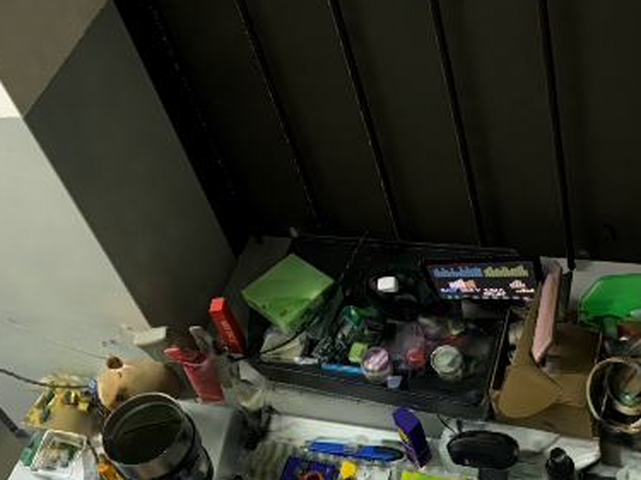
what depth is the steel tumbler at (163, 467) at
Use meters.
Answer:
1.17 metres
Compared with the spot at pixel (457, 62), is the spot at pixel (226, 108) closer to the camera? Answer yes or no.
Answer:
no
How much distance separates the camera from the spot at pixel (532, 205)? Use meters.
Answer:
1.31 metres
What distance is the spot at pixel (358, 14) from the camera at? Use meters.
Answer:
1.16 metres
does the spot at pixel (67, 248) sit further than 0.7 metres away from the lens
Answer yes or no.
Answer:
yes
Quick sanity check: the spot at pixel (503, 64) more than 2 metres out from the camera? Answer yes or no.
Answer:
no
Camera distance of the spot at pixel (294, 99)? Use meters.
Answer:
1.30 metres
